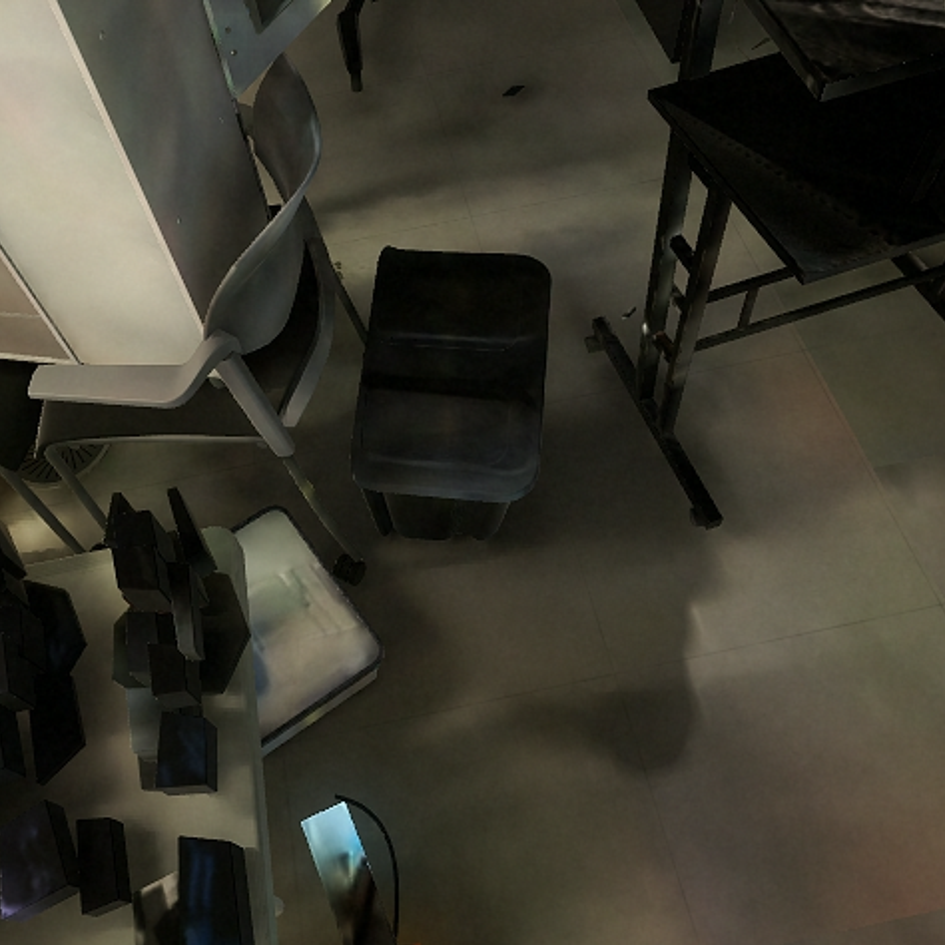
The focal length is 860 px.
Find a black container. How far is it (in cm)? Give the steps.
Position in the image: (431, 417)
Edges: (363, 367), (546, 381)
Apparent size = sqrt((546 - 363)^2 + (381 - 367)^2) = 184 px
Physical size: about 33.2 cm
Distance = focal length * physical size / apparent size = 860 * 33.2 / 184 = 155.2 cm
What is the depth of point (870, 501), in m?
1.660
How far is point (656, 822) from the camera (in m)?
1.400
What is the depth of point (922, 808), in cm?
137.6
